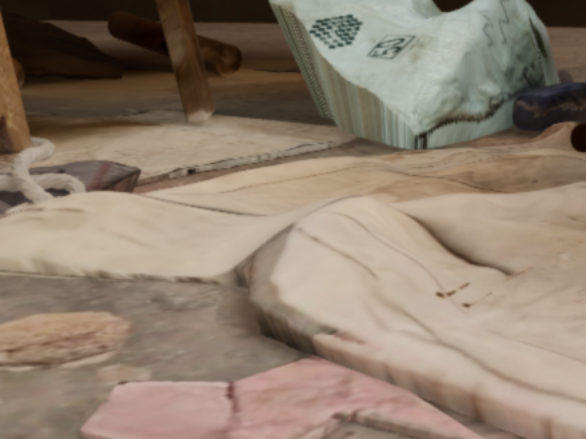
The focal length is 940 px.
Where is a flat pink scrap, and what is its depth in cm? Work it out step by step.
Position in the image: (297, 416)
Edges: (82, 426), (426, 402)
Size in the image = √((426 - 82)² + (426 - 402)²) = 345 px
Physical size ≈ 12.6 cm
Depth = focal length · physical size / size in the image = 940 · 12.6 / 345 = 34.3 cm
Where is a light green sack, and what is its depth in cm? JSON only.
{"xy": [417, 72], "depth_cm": 88.9}
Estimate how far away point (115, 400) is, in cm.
35.5
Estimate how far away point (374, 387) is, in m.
0.364
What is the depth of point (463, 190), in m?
0.698
